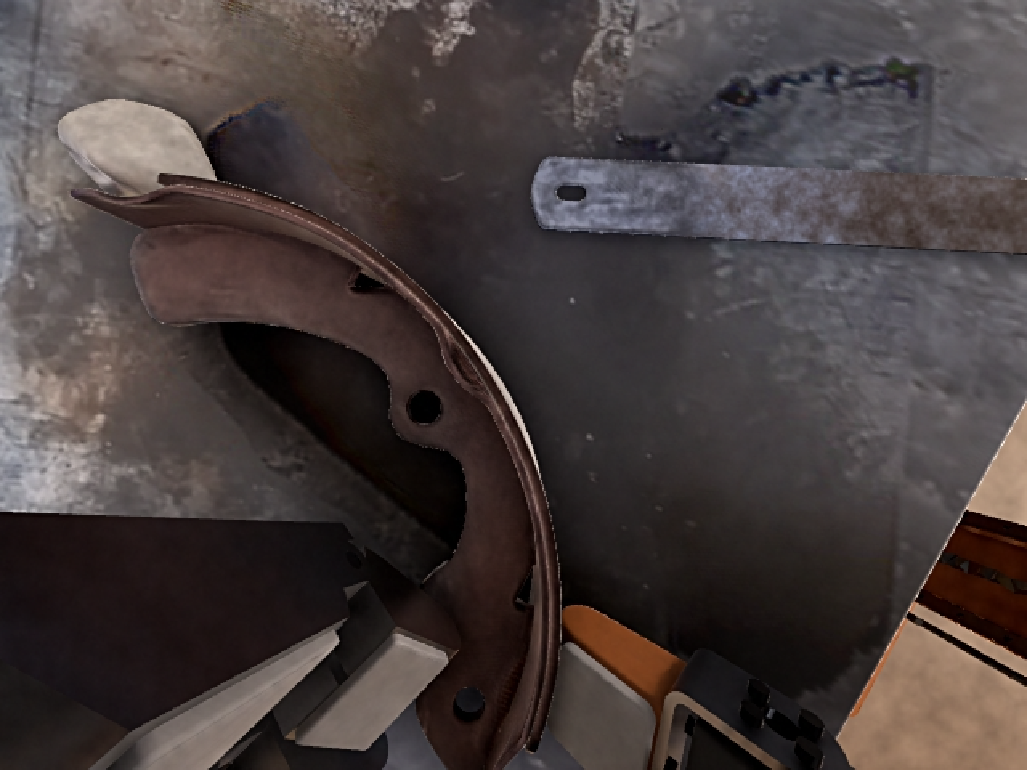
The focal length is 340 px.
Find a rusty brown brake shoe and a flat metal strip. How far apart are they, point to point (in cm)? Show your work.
Rusty brown brake shoe: pixel (214, 276), depth ≈ 10.7 cm
Flat metal strip: pixel (840, 199), depth ≈ 12.3 cm
Offset across the image ≈ 21.2 cm
Depth offset = 12.3 - 10.7 = 1.6 cm
Distance = √(offset across the image² + depth offset²) = √(21.2² + 1.6²) = 21.3 cm
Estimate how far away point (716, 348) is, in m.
0.12
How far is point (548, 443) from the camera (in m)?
0.12
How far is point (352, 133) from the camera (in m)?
0.13
